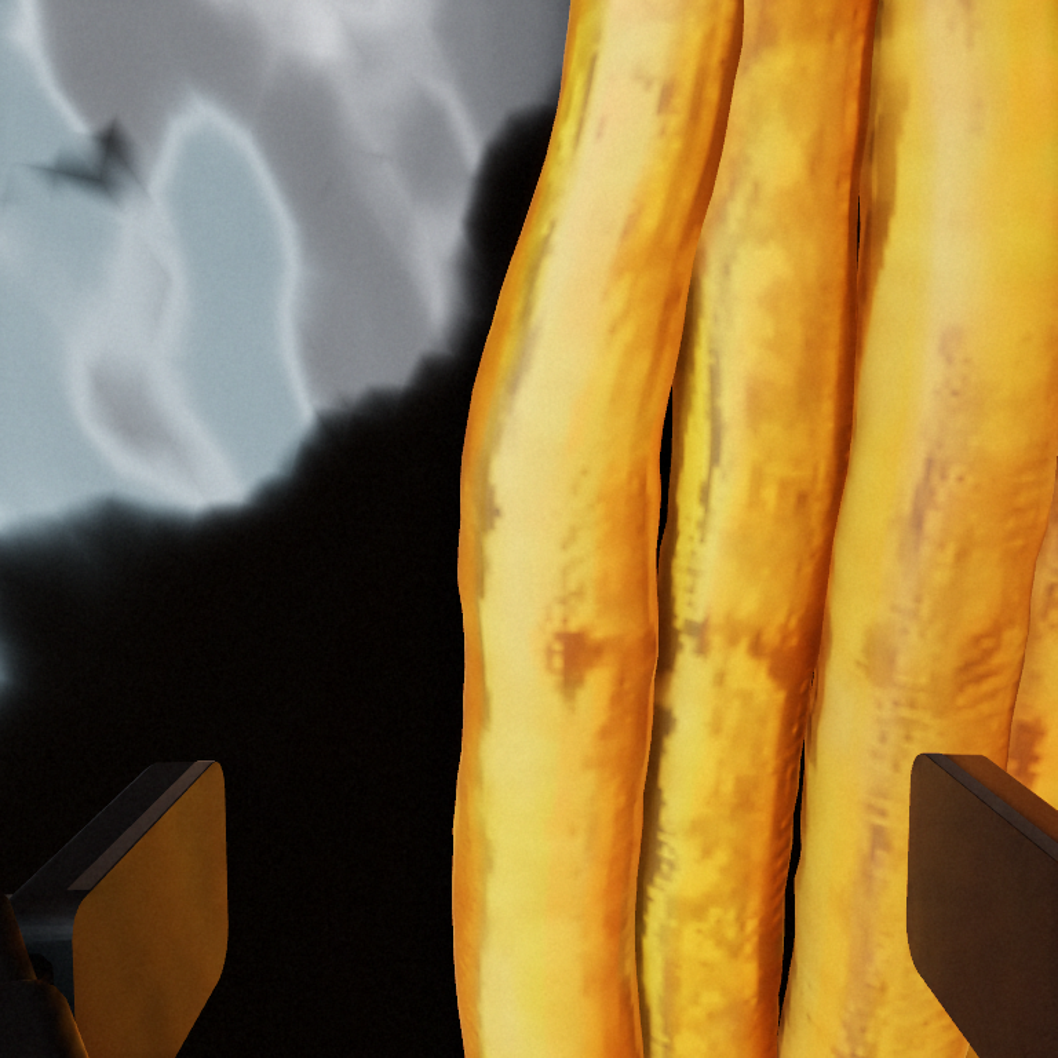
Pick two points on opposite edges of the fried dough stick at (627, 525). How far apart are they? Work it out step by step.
True size ≈ 6.3 cm
Edges: (460, 515), (833, 538)
Apparent size = √((833 - 460)² + (538 - 515)²) = 374 px
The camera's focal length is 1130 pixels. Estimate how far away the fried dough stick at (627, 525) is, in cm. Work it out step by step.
Depth = focal length × true size / apparent size = 1130 × 6.3 / 374 = 19.0 cm
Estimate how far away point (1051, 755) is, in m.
0.190
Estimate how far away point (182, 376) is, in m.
0.198
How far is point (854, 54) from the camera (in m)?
0.169
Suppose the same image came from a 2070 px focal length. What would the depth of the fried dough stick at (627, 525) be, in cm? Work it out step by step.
Depth = focal length × true size / apparent size = 2070 × 6.3 / 374 = 34.9 cm
